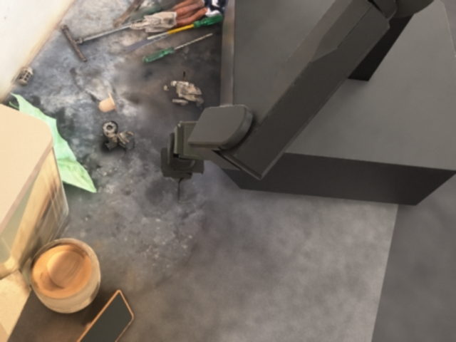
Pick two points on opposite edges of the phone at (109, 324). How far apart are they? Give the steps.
Actual size ≈ 6.9 cm
Edge pixels: (97, 315), (121, 334)
Size in pixels = √((121 - 97)² + (334 - 315)²) = 31 px
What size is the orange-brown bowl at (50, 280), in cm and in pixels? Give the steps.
Actual size ≈ 11.8 cm
Edge pixels: (32, 271), (91, 271)
Size in pixels = 91 - 32 = 59 px
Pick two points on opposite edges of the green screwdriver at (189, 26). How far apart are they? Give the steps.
Actual size ≈ 24.6 cm
Edge pixels: (147, 38), (222, 17)
Size in pixels = √((222 - 147)² + (38 - 17)²) = 78 px
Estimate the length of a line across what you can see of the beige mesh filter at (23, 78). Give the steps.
Actual size ≈ 5.5 cm
Edge pixels: (20, 85), (29, 67)
Size in pixels = √((29 - 20)² + (85 - 67)²) = 20 px
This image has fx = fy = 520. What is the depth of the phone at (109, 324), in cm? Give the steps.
Distance = focal length × actual size / size in pixels = 520 × 6.9 / 31 = 115.7 cm
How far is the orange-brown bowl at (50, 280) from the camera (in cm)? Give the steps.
Distance = focal length × actual size / size in pixels = 520 × 11.8 / 59 = 104.0 cm
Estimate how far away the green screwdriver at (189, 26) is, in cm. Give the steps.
Distance = focal length × actual size / size in pixels = 520 × 24.6 / 78 = 164.0 cm
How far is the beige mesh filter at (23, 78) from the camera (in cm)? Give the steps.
Distance = focal length × actual size / size in pixels = 520 × 5.5 / 20 = 143.0 cm
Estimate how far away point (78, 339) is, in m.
1.141
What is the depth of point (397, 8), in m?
0.839
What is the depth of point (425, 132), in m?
1.263
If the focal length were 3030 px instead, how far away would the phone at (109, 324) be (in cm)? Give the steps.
Distance = focal length × actual size / size in pixels = 3030 × 6.9 / 31 = 674.4 cm
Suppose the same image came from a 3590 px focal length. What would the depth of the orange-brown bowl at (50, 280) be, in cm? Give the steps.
Distance = focal length × actual size / size in pixels = 3590 × 11.8 / 59 = 718.0 cm
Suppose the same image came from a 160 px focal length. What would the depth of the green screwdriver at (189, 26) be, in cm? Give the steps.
Distance = focal length × actual size / size in pixels = 160 × 24.6 / 78 = 50.5 cm
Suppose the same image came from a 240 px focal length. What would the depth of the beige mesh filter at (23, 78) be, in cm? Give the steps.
Distance = focal length × actual size / size in pixels = 240 × 5.5 / 20 = 66.0 cm
